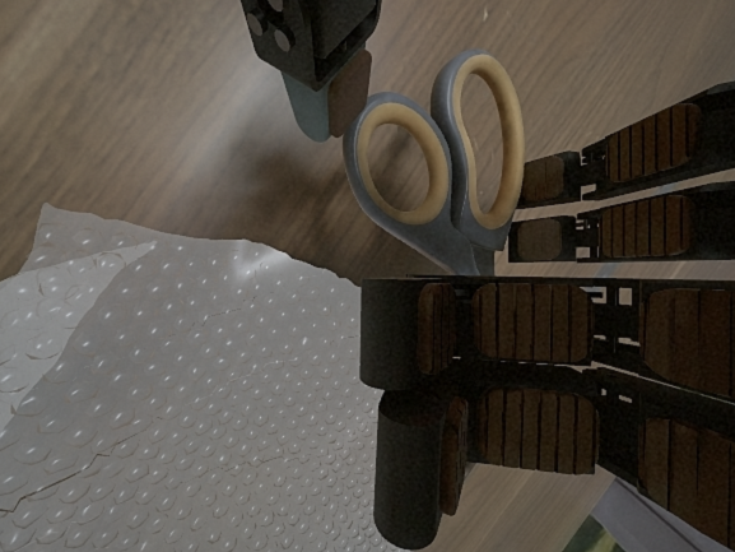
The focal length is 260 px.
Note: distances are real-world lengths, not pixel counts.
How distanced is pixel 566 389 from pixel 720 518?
0.025 m

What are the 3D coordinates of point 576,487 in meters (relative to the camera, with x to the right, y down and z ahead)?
(0.250, 0.253, 0.328)

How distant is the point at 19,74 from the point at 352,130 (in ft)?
0.413

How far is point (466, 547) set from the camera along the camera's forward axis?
277 mm

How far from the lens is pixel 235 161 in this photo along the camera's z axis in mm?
123

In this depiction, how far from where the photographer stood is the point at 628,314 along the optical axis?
0.209 ft

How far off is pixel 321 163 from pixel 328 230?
0.035 meters

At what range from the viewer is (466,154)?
0.348 ft

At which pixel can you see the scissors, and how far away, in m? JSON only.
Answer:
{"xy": [454, 176], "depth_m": 0.113}

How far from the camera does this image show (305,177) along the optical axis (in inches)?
5.33

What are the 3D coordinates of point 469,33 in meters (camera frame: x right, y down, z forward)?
(0.056, -0.137, 0.147)

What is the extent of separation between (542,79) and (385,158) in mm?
121

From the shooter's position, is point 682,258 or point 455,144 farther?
point 455,144

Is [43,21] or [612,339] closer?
[612,339]

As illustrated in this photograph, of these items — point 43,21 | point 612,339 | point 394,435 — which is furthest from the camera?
point 43,21

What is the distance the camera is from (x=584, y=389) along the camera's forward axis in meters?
0.063

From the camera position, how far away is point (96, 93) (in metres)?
0.100

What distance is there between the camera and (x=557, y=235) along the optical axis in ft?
0.367
